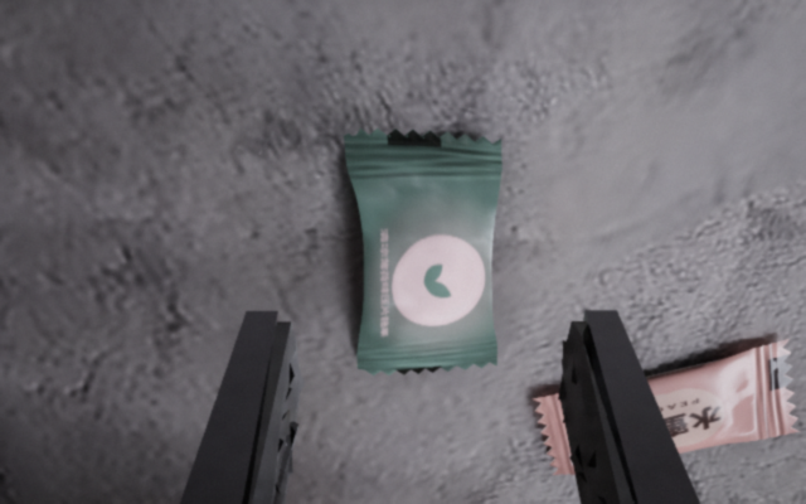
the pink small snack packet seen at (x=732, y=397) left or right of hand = right
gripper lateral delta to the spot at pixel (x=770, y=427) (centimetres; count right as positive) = +7.1
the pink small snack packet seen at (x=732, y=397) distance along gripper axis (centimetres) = 2.6
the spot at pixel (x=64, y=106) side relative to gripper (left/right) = left
